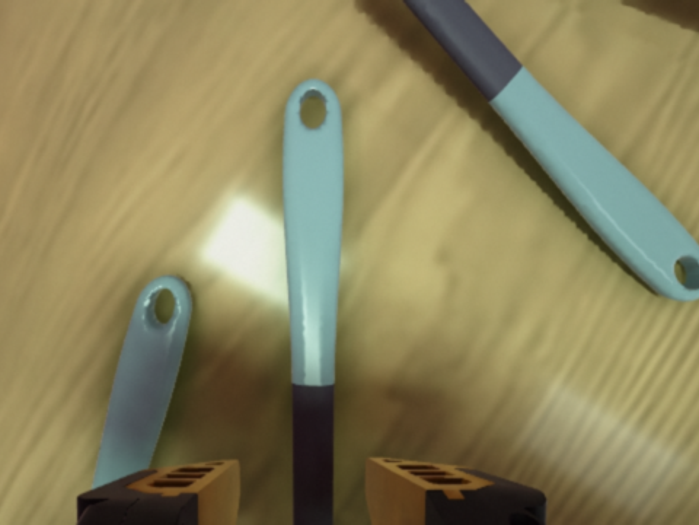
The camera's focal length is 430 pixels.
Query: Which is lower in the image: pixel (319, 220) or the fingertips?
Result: The fingertips.
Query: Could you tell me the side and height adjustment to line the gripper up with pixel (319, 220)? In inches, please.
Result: Right 0.2 inches and up 3.6 inches.
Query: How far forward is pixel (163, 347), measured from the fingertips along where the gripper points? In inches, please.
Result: 0.5 inches.
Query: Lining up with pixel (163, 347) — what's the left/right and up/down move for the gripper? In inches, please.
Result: Left 2.1 inches and up 1.7 inches.
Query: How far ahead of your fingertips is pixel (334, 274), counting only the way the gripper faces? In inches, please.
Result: 0.3 inches.
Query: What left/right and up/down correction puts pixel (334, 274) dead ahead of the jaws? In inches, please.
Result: Right 0.4 inches and up 2.8 inches.
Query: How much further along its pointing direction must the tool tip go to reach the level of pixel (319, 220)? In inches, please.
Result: 0.4 inches.
